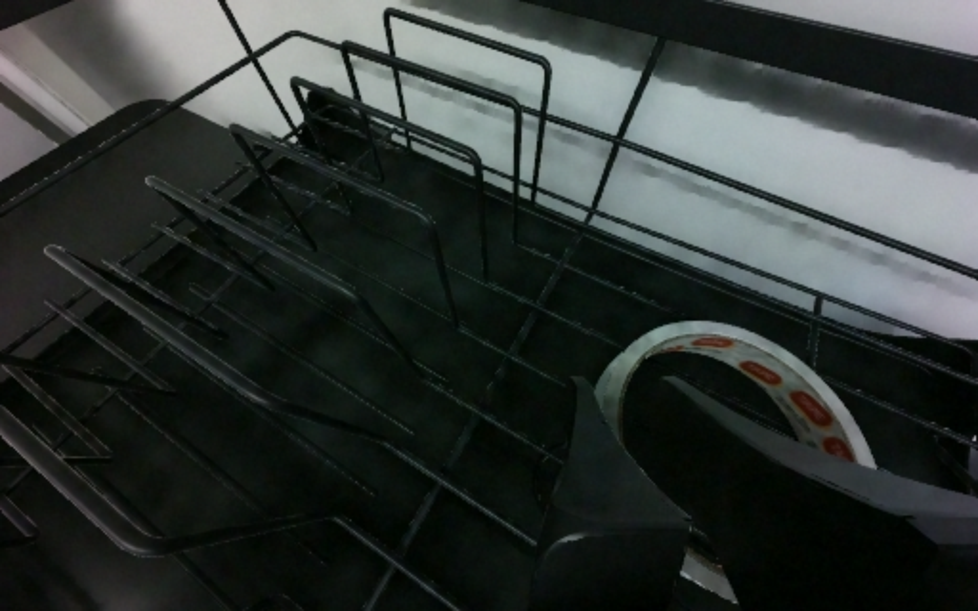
- the spot at pixel (438, 442) lateral displacement from the jaws: left: 0.069 m
- the black dish rack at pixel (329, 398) left/right of gripper: left
- jaws-to-spot at pixel (826, 283) translation: right: 0.143 m, up: 0.023 m, forward: 0.075 m
- depth reading for the black dish rack: 0.162 m
- the spot at pixel (197, 369) lateral side vs the fingertips: left
